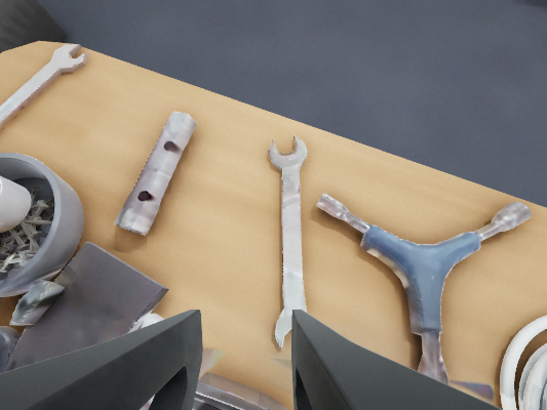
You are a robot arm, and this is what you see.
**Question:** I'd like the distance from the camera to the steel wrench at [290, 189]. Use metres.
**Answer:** 0.181 metres

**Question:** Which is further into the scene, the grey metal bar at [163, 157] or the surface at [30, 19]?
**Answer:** the surface at [30, 19]

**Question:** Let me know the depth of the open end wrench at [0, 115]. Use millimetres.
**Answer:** 198 millimetres

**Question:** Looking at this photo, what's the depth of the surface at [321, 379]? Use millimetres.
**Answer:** 39 millimetres

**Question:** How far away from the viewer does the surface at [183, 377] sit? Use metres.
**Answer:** 0.068 metres

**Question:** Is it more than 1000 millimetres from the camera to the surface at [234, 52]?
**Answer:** no

